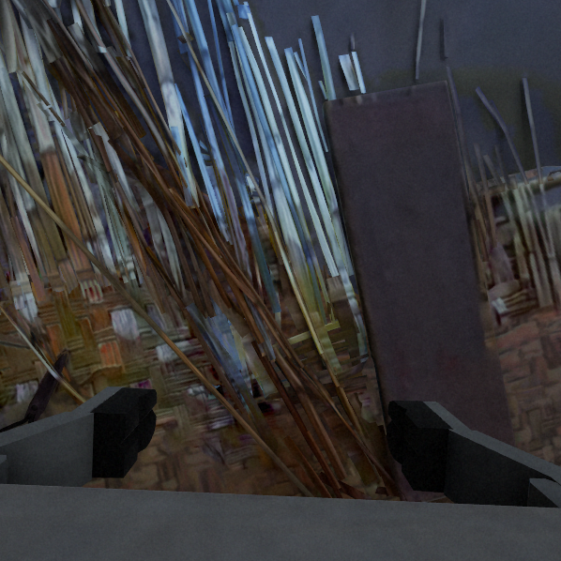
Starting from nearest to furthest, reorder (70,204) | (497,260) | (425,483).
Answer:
(425,483) → (70,204) → (497,260)

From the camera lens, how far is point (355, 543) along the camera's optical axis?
0.096ft

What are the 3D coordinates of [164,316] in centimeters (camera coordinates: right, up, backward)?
(-16.7, -5.1, -36.0)

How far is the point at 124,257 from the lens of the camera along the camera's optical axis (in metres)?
0.36

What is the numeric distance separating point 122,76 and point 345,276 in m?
0.41

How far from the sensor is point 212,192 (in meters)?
0.34

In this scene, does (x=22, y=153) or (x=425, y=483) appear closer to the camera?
(x=425, y=483)

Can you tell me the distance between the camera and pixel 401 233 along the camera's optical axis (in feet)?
1.12

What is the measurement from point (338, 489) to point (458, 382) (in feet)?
0.75

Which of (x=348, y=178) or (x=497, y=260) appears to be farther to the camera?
(x=497, y=260)

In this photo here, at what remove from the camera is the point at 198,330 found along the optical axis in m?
0.34

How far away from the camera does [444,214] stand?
1.123 feet

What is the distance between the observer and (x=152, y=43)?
1.122ft

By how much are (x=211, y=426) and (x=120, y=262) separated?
0.27m

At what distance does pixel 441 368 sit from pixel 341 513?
0.39 metres

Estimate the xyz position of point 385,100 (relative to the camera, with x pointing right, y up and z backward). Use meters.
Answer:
(0.141, 0.244, -0.334)

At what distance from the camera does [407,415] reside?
0.07 meters
